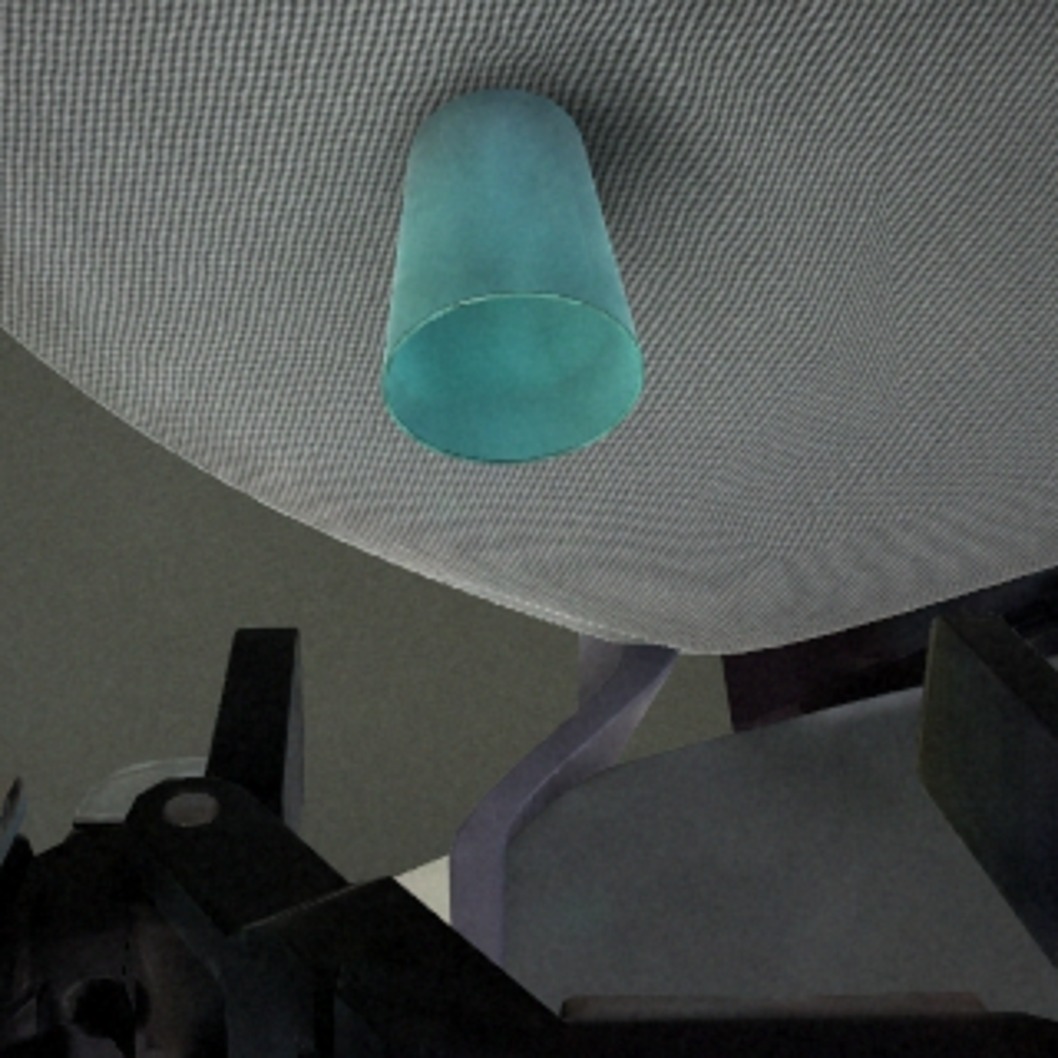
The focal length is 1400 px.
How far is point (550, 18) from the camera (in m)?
0.270
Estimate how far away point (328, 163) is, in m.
0.299
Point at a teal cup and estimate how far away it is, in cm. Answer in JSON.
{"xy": [507, 206], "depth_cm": 25.5}
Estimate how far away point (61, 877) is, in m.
0.117
